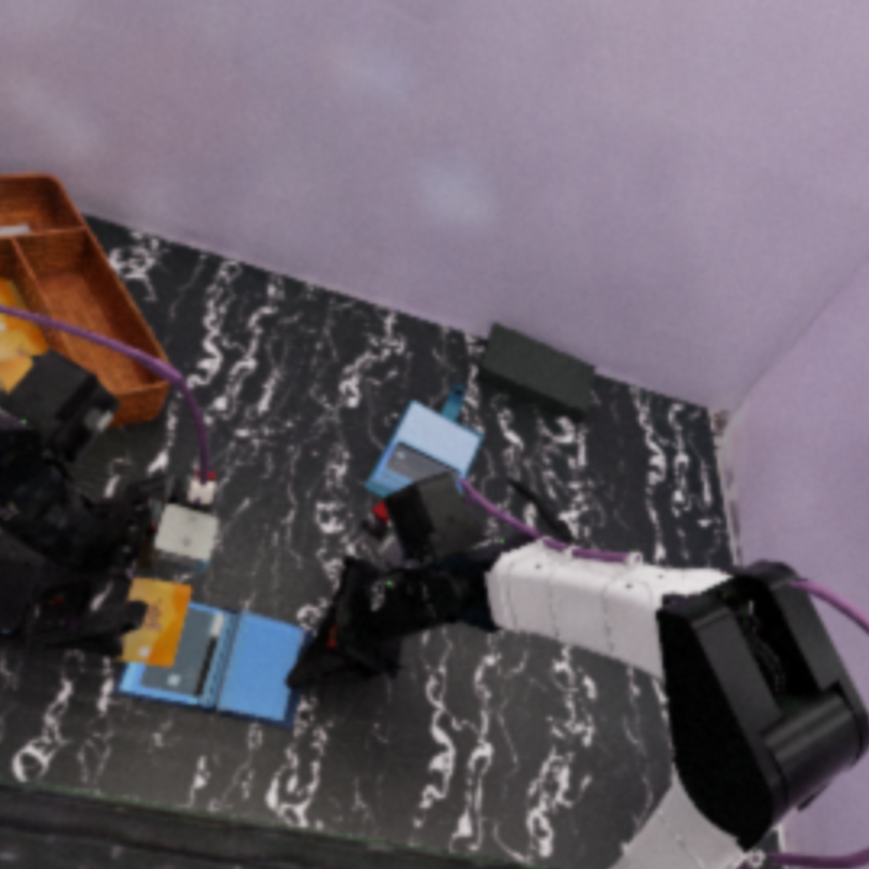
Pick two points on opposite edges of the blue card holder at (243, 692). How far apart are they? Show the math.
Real span ≈ 10.3 cm
Edges: (203, 713), (225, 607)
Span in the image = √((225 - 203)² + (713 - 607)²) = 108 px
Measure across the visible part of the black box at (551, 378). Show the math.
Real span ≈ 16.0 cm
Edges: (485, 350), (591, 396)
Span in the image = √((591 - 485)² + (396 - 350)²) = 116 px
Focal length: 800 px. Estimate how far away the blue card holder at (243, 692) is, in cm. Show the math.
Depth = focal length · real span / span in the image = 800 · 10.3 / 108 = 76.3 cm
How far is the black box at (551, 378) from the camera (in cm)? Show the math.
Depth = focal length · real span / span in the image = 800 · 16.0 / 116 = 110.3 cm
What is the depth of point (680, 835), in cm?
48.9
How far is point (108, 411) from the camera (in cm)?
60.3
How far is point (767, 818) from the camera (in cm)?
39.9
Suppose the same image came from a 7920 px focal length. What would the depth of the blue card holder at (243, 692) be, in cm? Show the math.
Depth = focal length · real span / span in the image = 7920 · 10.3 / 108 = 755.3 cm
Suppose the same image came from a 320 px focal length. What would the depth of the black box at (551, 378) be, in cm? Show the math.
Depth = focal length · real span / span in the image = 320 · 16.0 / 116 = 44.1 cm
